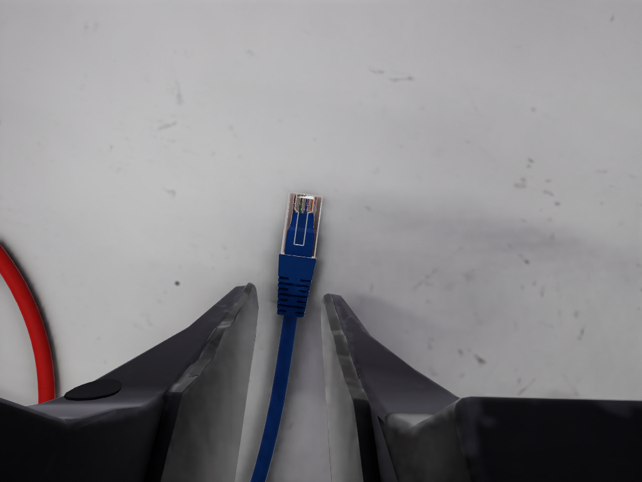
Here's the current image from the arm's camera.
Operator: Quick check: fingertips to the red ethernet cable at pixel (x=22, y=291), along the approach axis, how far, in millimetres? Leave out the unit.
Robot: 16
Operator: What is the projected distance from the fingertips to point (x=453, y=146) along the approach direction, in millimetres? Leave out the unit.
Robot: 60
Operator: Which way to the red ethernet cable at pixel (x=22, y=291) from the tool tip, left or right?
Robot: left
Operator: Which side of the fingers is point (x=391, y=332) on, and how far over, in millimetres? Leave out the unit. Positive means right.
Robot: 35
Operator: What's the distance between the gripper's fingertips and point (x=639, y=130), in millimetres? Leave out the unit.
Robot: 142
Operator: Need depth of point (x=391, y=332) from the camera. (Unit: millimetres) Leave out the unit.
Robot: 183
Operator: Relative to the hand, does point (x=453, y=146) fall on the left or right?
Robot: right
